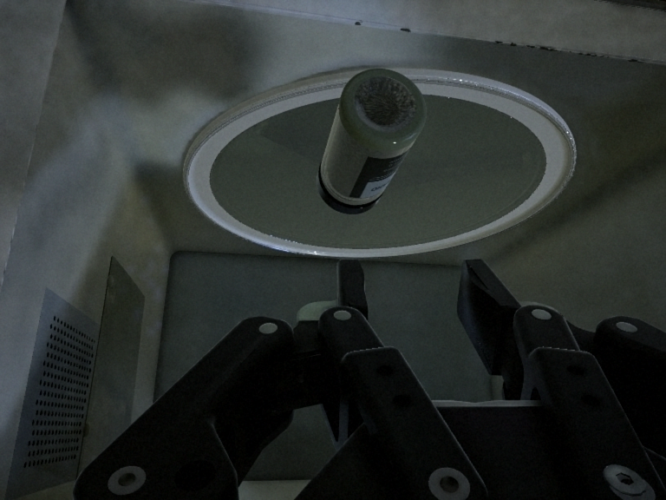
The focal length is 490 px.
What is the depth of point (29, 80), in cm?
18.3
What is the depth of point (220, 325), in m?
0.503
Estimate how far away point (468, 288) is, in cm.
15.3
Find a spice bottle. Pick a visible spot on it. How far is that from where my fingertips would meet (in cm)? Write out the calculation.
Where the fingertips would meet: pixel (407, 284), depth ≈ 17.0 cm
Spice bottle: pixel (355, 148), depth ≈ 24.5 cm
Ahead = object depth - fingertip depth = 24.5 - 17.0 = 7.5 cm
Right of the fingertips ≈ -1.5 cm
Down from the fingertips ≈ -6.3 cm
Total distance = sqrt(ahead^2 + right^2 + down^2) = sqrt(7.5^2 + (-1.5)^2 + (-6.3)^2) = 9.9 cm
